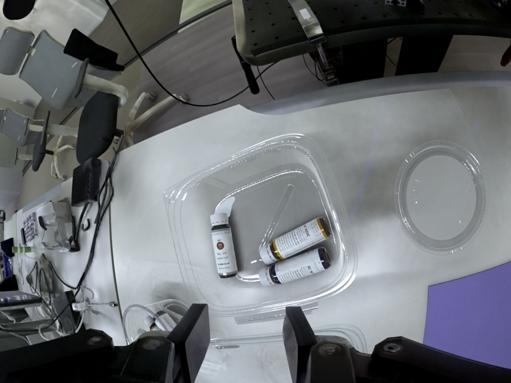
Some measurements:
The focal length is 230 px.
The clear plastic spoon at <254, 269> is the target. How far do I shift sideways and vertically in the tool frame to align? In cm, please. Right 0.4 cm, then down 1.4 cm
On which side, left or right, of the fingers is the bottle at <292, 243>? Right
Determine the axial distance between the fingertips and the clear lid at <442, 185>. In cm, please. Approximately 8.8 cm
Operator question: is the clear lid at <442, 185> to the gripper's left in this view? No
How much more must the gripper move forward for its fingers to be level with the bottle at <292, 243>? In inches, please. Approximately 5.1 in
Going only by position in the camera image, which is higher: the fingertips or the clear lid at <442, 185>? The clear lid at <442, 185>
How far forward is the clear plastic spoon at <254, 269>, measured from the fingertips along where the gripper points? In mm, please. Approximately 171 mm
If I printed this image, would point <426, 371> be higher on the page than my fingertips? No
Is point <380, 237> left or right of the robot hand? Right
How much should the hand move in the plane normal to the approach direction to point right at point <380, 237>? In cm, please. Right 13.9 cm, then up 2.5 cm
